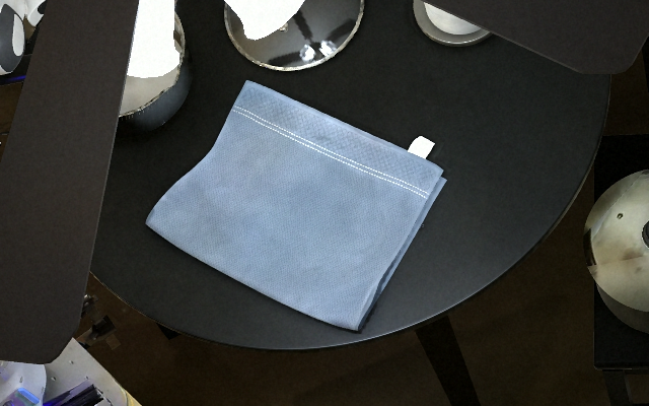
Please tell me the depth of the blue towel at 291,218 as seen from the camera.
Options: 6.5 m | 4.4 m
4.4 m
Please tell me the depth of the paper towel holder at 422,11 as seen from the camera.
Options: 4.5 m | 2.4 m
4.5 m
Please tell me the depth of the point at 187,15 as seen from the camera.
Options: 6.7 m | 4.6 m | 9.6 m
4.6 m
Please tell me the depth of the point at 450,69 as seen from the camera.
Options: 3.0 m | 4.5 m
4.5 m
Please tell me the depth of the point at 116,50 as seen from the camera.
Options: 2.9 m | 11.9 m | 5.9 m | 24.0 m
2.9 m
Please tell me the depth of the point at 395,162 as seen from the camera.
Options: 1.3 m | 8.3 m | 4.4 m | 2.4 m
4.4 m
